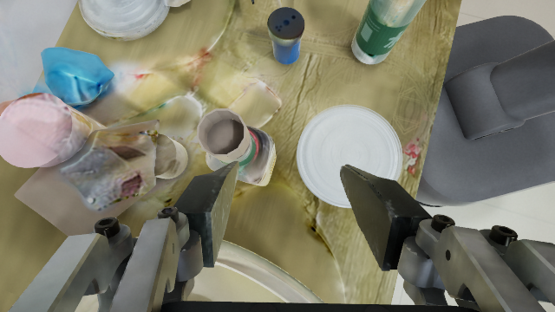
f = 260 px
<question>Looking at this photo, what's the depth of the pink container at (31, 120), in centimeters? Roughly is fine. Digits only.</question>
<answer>29</answer>
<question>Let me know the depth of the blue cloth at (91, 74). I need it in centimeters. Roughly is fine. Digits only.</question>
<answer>36</answer>
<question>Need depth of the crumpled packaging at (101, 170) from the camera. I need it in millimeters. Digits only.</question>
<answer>306</answer>
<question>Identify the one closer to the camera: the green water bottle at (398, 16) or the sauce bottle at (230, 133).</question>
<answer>sauce bottle</answer>
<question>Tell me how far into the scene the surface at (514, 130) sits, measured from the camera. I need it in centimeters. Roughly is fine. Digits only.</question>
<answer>78</answer>
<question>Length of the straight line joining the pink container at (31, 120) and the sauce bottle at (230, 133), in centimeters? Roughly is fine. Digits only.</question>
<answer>25</answer>
